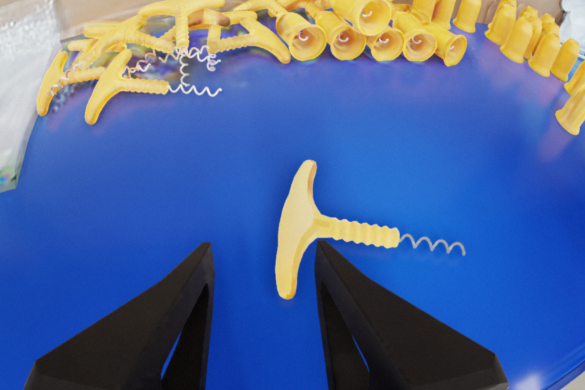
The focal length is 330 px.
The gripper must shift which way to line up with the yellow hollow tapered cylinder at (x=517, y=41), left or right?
right
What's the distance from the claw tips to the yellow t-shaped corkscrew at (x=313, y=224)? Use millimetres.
about 53 mm
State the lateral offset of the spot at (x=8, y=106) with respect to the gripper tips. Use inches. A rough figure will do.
10 in left
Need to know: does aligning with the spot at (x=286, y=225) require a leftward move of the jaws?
nope
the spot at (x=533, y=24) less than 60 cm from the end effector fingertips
yep
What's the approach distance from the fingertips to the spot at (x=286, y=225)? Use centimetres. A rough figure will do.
about 4 cm
